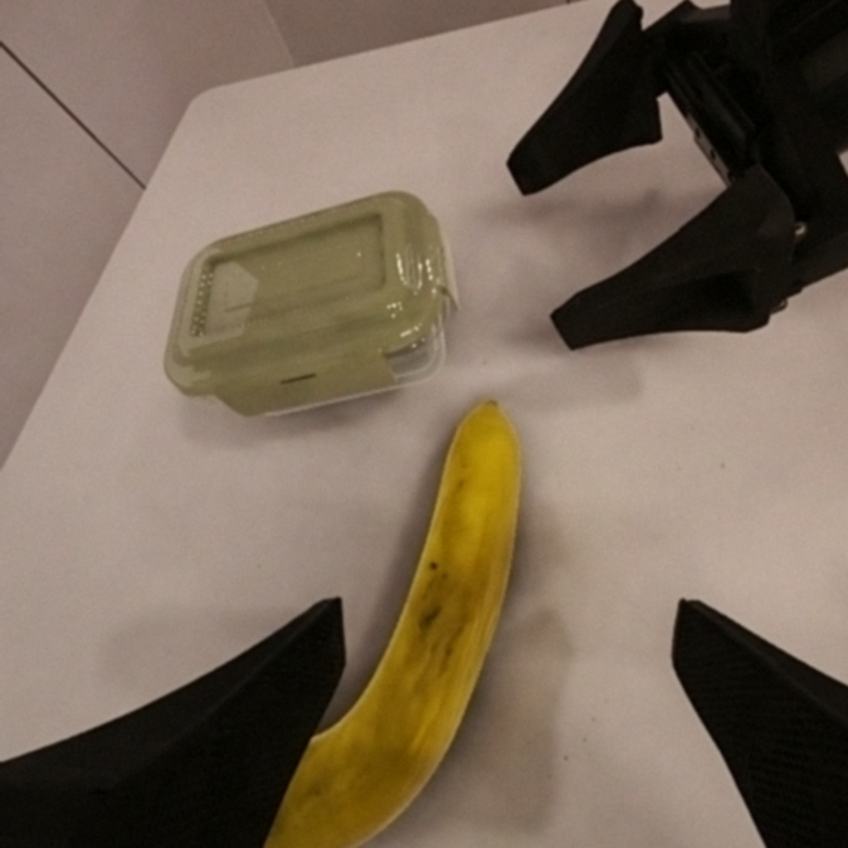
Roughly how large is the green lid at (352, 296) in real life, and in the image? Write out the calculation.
True span: about 13.9 cm
Endpoints: (167, 343), (453, 271)
Apparent span = sqrt((453 - 167)^2 + (343 - 271)^2) = 295 px
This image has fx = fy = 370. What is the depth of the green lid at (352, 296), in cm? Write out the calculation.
Depth = focal length * true span / apparent span = 370 * 13.9 / 295 = 17.4 cm
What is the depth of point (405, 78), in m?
0.336
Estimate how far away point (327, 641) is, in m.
0.102
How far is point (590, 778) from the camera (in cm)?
13.7
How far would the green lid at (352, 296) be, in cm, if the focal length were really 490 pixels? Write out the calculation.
Depth = focal length * true span / apparent span = 490 * 13.9 / 295 = 23.1 cm
